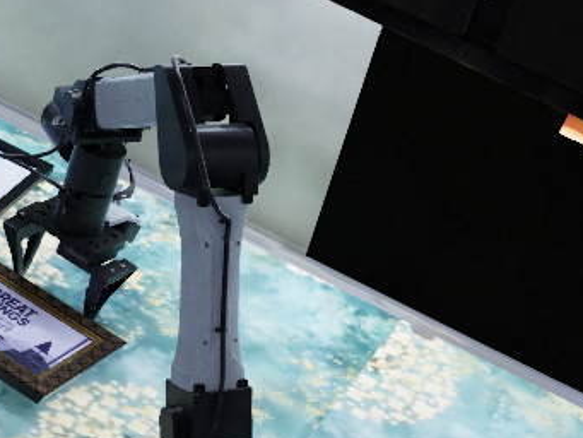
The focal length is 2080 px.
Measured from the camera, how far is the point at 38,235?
2.367 meters

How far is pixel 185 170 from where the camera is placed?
6.503 feet

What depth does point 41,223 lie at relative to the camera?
7.535 ft

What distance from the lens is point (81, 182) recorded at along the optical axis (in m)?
2.259

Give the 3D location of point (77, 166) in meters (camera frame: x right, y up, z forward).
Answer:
(-0.232, 0.057, 2.256)

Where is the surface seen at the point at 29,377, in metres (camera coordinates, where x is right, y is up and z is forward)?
(-0.278, -0.168, 2.200)

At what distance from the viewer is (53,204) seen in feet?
7.661

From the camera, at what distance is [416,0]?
6.156 ft

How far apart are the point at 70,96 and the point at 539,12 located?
1.938 ft

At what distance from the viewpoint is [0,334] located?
2.260m

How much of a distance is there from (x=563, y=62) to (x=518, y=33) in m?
0.047

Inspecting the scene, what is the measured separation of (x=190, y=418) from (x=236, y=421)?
1.96 inches

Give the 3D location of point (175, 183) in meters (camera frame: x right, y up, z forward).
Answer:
(-0.112, 0.034, 2.004)

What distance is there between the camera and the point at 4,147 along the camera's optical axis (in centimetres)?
255.6

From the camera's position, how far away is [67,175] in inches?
89.49

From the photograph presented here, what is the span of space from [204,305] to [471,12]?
15.53 inches
